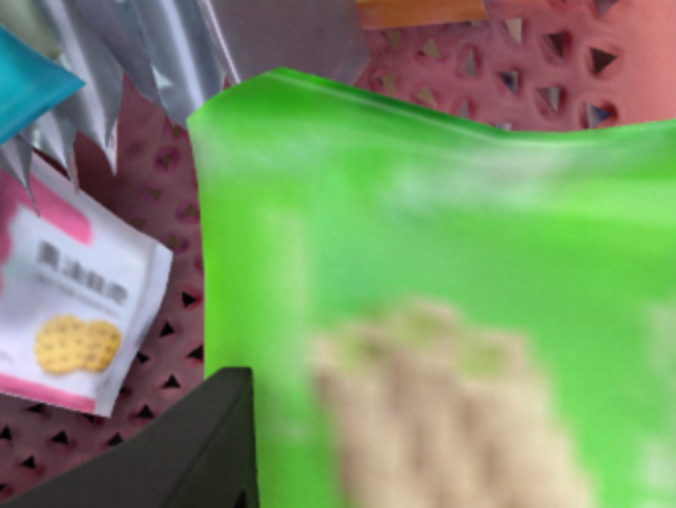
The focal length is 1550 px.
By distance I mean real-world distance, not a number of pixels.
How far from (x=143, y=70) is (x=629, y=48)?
0.106m

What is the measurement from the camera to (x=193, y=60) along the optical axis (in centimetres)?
32.4

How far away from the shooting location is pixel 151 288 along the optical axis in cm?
41.3

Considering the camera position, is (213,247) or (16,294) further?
(16,294)

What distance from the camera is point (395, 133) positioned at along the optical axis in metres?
0.147

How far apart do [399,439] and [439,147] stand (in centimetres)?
3.1

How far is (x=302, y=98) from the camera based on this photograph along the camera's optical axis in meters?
0.144

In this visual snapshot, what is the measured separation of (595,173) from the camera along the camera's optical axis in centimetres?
14.8

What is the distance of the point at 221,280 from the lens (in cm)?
15.2

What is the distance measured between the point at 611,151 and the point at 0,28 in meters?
0.193

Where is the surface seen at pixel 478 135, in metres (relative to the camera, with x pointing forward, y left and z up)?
(0.147, -0.013, 0.011)

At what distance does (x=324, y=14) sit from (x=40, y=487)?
0.756 feet

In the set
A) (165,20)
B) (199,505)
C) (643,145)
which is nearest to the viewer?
(199,505)

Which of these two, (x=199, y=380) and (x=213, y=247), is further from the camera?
(x=199, y=380)

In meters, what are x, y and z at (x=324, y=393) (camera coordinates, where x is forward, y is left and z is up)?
(0.157, 0.001, -0.014)

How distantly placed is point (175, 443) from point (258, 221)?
0.100ft

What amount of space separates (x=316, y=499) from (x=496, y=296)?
0.029 m

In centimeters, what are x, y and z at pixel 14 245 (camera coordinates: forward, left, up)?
(39.0, 8.0, 0.2)

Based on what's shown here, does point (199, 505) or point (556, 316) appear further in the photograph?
point (556, 316)

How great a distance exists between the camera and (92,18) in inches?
12.99

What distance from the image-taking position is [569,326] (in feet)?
0.502

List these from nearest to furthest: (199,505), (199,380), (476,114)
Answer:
(199,505), (476,114), (199,380)

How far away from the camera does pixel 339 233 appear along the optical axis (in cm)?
15.1
